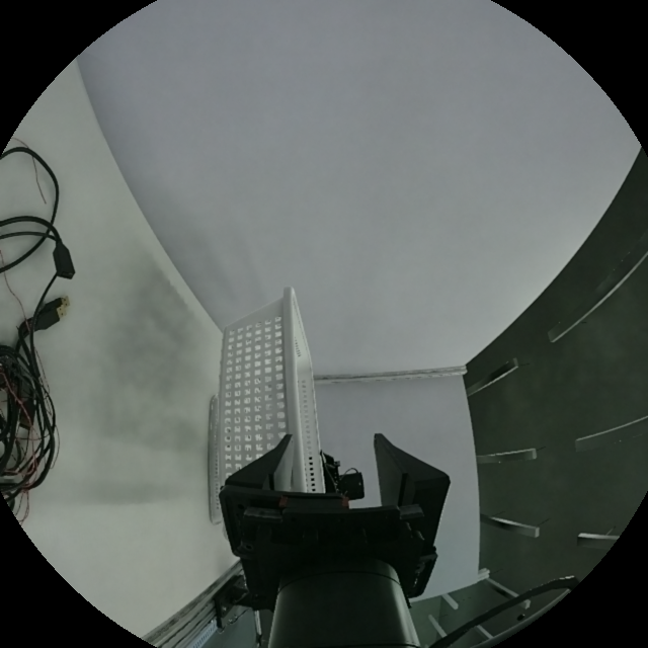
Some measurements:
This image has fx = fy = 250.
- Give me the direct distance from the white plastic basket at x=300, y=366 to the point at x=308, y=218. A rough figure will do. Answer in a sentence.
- A string stretched from the white plastic basket at x=300, y=366 to the point at x=308, y=218 would measure 30 cm.
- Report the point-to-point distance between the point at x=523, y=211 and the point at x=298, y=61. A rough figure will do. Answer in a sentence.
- The point at x=523, y=211 and the point at x=298, y=61 sit about 42 cm from each other.
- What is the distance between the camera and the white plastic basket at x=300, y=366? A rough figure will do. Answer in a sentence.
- The depth of the white plastic basket at x=300, y=366 is 52 cm.
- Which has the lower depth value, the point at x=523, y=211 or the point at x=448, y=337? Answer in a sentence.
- In this photo, of the point at x=523, y=211 and the point at x=448, y=337, the one closer to the camera is the point at x=523, y=211.
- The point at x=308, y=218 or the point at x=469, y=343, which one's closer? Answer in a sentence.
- Of the point at x=308, y=218 and the point at x=469, y=343, the one nearer the lens is the point at x=308, y=218.
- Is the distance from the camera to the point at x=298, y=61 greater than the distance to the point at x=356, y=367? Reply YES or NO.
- NO
